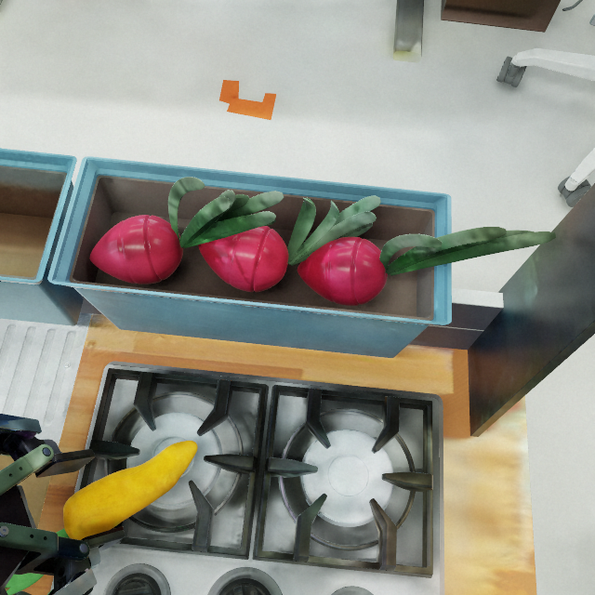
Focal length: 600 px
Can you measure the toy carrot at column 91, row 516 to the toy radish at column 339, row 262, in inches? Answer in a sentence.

Between the toy carrot at column 91, row 516 and the toy radish at column 339, row 262, the distance is 9.7 in.

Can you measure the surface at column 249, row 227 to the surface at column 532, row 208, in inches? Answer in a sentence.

Between the surface at column 249, row 227 and the surface at column 532, row 208, the distance is 43.2 in.

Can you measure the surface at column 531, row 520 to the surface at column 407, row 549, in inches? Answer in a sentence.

Between the surface at column 531, row 520 and the surface at column 407, row 549, the distance is 4.4 in.

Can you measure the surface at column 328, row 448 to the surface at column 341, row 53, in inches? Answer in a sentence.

Between the surface at column 328, row 448 and the surface at column 341, row 53, the distance is 49.1 in.

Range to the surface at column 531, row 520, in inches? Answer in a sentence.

The camera depth at the surface at column 531, row 520 is 19.5 in.

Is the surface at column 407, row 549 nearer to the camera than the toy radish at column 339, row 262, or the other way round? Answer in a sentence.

Checking the toy radish at column 339, row 262 against the surface at column 407, row 549, the one with less depth is the toy radish at column 339, row 262.

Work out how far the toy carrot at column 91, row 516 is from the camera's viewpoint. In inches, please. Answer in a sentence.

Along the camera's viewing axis, the toy carrot at column 91, row 516 is 16.6 in out.

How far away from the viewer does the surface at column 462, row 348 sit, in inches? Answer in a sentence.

The camera depth at the surface at column 462, row 348 is 21.8 in.

